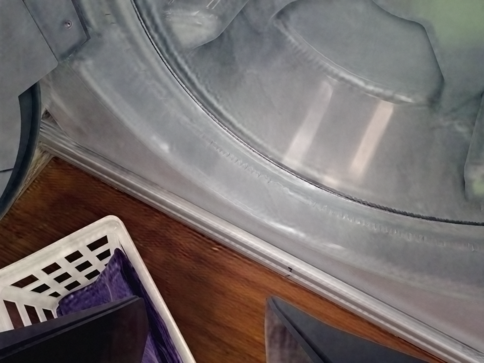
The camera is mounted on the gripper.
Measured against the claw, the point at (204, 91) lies left.
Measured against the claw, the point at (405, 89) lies right.
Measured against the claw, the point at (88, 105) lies left.
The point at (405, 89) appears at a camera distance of 26.5cm.
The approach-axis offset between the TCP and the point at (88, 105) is 15.4cm.
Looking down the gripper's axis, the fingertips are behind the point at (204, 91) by 16.4cm.
